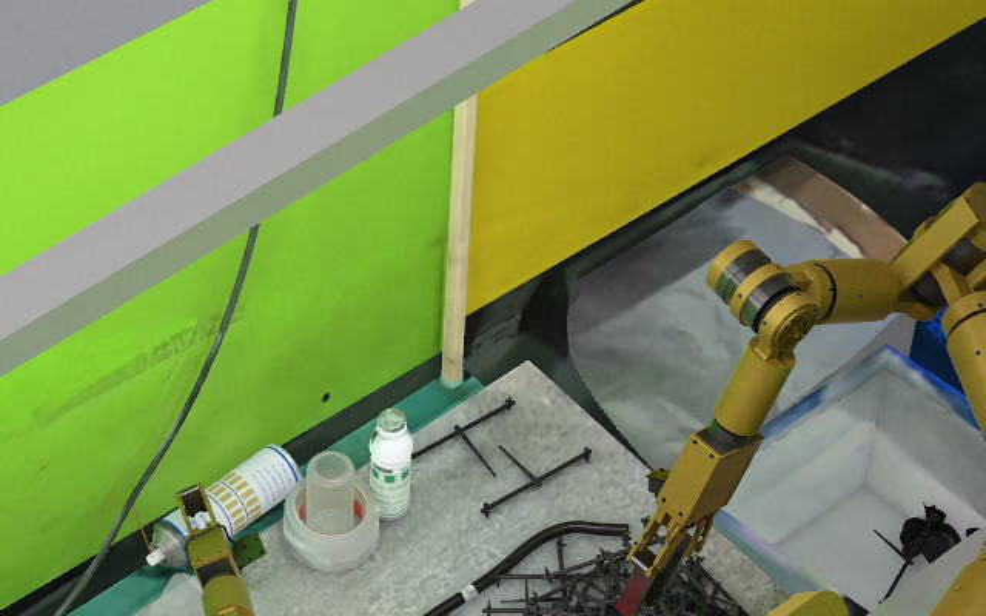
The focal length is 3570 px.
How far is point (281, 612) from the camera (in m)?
3.93
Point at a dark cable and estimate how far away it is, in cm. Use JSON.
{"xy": [77, 590], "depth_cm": 385.6}
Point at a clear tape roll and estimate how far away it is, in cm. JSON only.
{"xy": [301, 547], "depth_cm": 395.6}
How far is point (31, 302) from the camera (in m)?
2.64
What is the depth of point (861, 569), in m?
4.93
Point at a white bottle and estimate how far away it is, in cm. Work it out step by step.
Location: (390, 496)
Edge pixels: (371, 470), (409, 470)
Span in the image = 409 - 371 = 38 px
Actual span ≈ 4.2 cm
Depth = focal length × actual span / span in the image = 3570 × 4.2 / 38 = 394.6 cm
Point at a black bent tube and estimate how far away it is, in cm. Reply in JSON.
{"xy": [538, 539], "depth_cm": 399.6}
